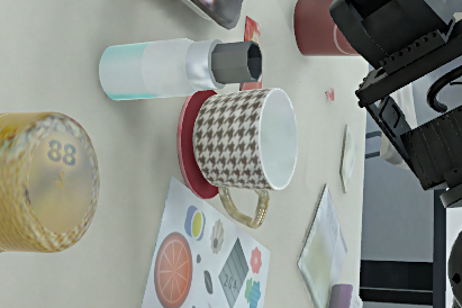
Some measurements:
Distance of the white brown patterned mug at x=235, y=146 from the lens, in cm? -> 56.5cm.
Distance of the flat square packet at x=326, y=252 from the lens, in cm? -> 84.9cm.
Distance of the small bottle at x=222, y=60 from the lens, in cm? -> 45.5cm.
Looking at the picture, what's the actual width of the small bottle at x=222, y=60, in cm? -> 3.6cm.
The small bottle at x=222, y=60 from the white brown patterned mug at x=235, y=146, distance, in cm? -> 12.2cm.
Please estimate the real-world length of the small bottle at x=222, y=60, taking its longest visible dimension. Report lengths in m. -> 0.104m.
